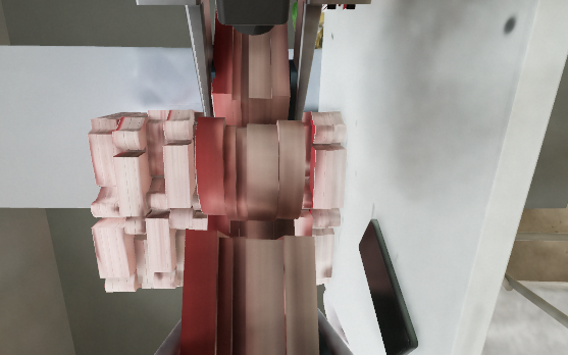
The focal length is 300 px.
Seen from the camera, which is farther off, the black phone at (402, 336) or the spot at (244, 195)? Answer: The black phone at (402, 336)
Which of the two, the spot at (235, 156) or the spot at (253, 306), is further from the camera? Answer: The spot at (235, 156)
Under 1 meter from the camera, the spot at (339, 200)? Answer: Yes
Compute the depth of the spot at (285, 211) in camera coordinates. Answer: ~0.116 meters
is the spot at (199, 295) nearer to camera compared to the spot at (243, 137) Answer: Yes
